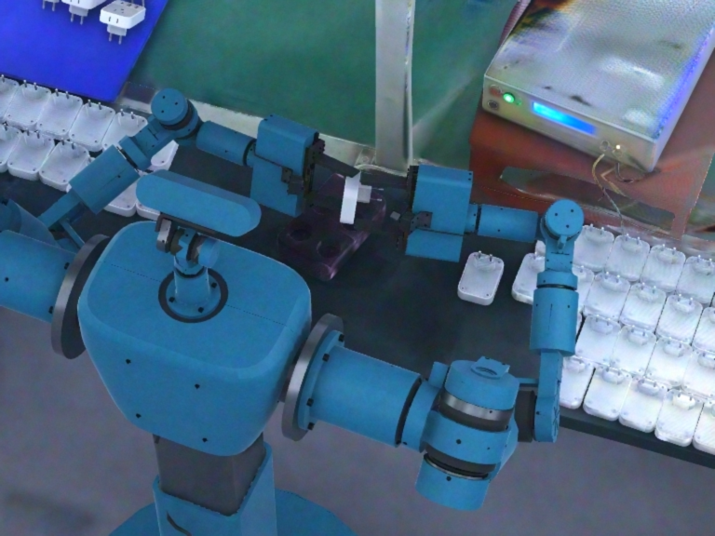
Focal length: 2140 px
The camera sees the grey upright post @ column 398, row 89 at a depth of 343 cm.
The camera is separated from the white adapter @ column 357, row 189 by 325 cm.
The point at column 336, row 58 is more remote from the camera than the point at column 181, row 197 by 110 cm.
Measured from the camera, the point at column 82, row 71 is 374 cm away.
